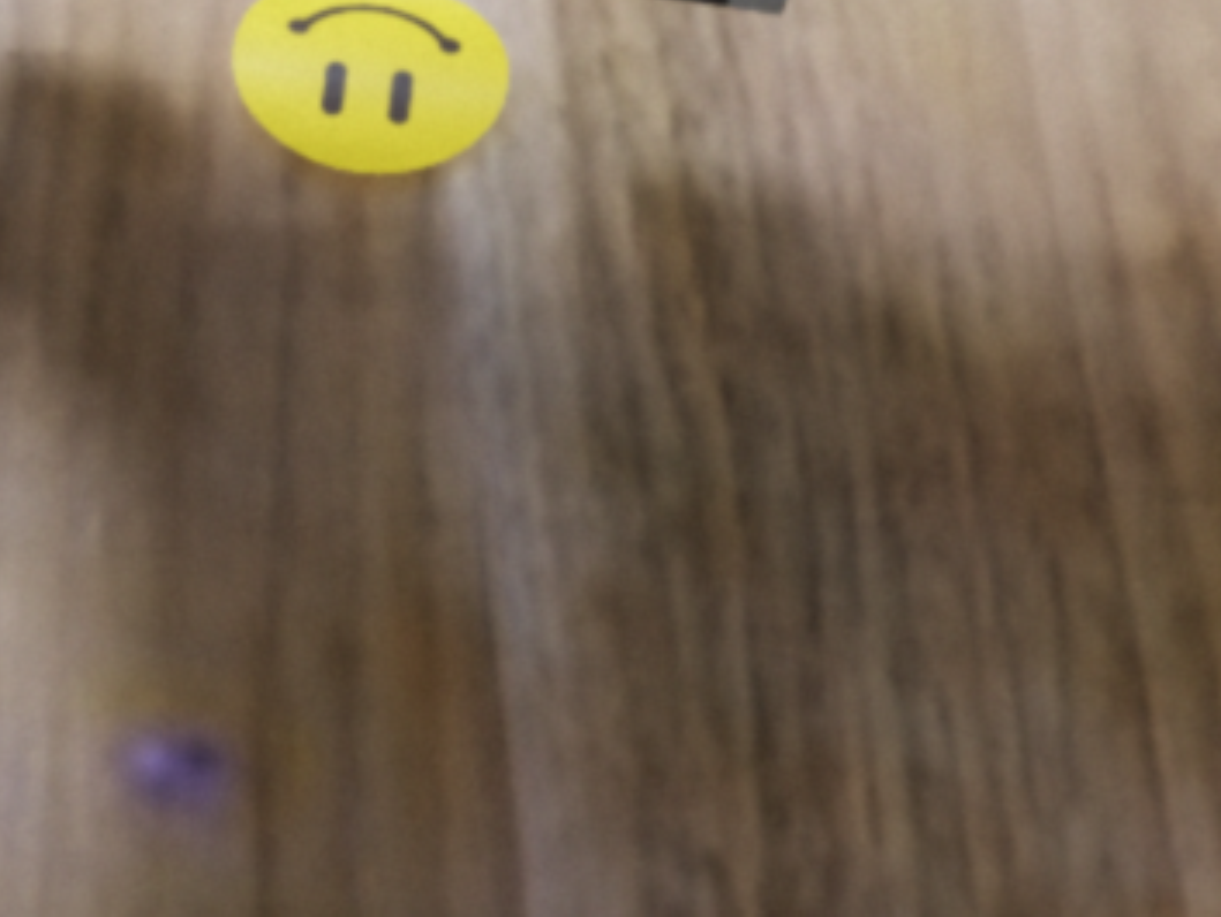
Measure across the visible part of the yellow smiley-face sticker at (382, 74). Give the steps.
Real span ≈ 2.5 cm
Opposite edges: (236, 74), (507, 74)
Span in the image = 507 - 236 = 271 px
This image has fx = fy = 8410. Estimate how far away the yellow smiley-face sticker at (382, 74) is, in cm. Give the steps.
Distance = focal length × real span / span in the image = 8410 × 2.5 / 271 = 77.6 cm
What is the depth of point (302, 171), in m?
0.76
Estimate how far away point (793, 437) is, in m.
0.74
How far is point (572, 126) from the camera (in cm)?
76.4
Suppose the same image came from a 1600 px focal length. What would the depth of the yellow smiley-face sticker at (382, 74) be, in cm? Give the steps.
Distance = focal length × real span / span in the image = 1600 × 2.5 / 271 = 14.8 cm
